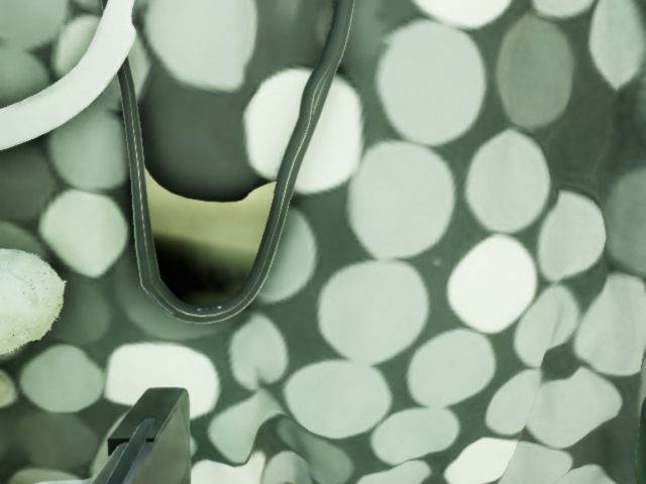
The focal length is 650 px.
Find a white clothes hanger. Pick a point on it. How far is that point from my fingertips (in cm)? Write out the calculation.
Where the fingertips would meet: pixel (404, 410), depth ≈ 13.0 cm
White clothes hanger: pixel (38, 114), depth ≈ 19.9 cm
Forward = object depth - fingertip depth = 19.9 - 13.0 = 6.9 cm
Right of the fingertips ≈ -10.3 cm
Down from the fingertips ≈ -7.3 cm
Distance = √(forward² + right² + down²) = √(6.9² + (-10.3)² + (-7.3)²) = 14.4 cm
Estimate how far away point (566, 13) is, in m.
0.26
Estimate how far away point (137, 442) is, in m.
0.09
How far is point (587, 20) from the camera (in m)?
0.26
